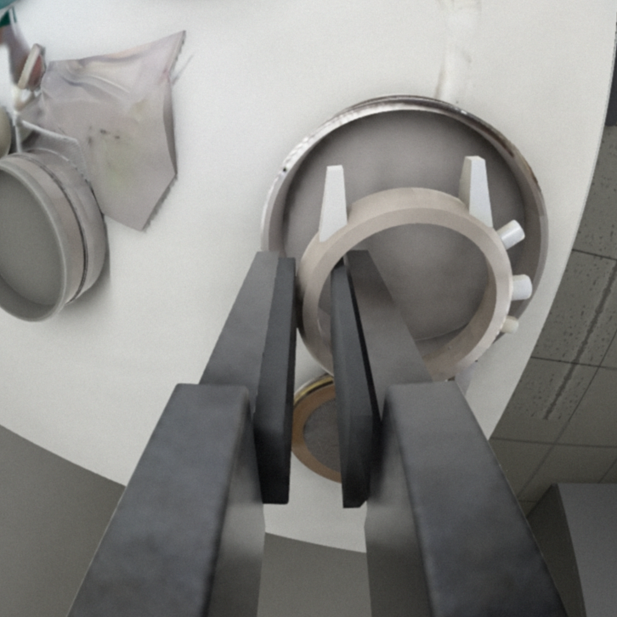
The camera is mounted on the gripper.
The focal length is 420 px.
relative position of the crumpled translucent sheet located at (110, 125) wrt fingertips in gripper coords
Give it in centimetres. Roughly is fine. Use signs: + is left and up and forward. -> [7, 3, 7]
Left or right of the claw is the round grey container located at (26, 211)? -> left
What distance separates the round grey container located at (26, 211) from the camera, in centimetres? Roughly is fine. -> 15
